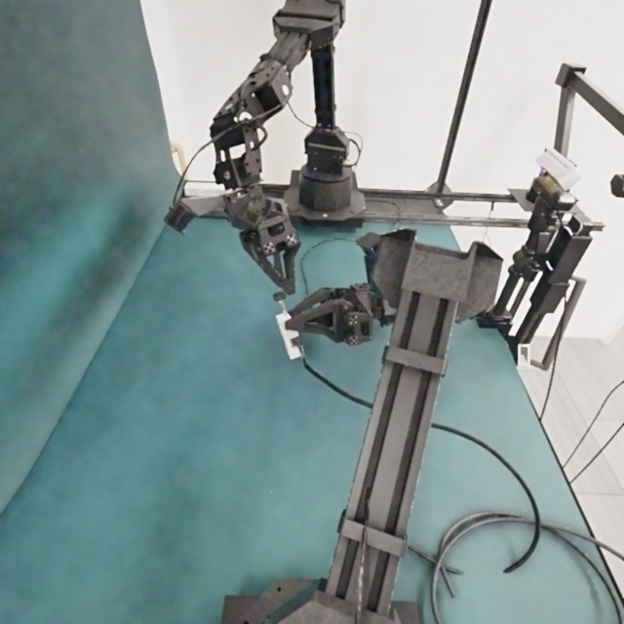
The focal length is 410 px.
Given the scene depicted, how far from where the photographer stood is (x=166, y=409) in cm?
59.6

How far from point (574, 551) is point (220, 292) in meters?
0.666

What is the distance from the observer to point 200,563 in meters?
0.449

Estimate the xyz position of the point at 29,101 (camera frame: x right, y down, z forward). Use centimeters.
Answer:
(-37.9, -28.2, 54.8)

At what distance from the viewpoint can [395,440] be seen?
272 millimetres

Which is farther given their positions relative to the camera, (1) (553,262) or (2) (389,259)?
(1) (553,262)

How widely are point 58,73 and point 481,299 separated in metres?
0.680

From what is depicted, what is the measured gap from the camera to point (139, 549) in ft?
1.498

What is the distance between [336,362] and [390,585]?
1.425 ft

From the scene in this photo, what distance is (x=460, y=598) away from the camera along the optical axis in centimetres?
43.3

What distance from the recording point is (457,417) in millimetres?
603

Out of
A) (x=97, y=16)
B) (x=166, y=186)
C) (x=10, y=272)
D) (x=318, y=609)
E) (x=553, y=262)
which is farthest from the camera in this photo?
(x=166, y=186)

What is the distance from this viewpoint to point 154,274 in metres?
0.839

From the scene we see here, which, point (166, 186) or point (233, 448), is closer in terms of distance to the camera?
point (233, 448)

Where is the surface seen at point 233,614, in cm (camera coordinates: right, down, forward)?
(-7.3, 28.1, 37.9)

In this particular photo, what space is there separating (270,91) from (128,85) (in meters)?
0.491

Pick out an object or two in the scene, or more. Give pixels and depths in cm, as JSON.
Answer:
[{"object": "coiled cable", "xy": [438, 566], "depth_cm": 44.2}, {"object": "white block holder", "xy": [281, 322], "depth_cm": 59.5}]

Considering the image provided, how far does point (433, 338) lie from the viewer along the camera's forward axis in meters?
0.292
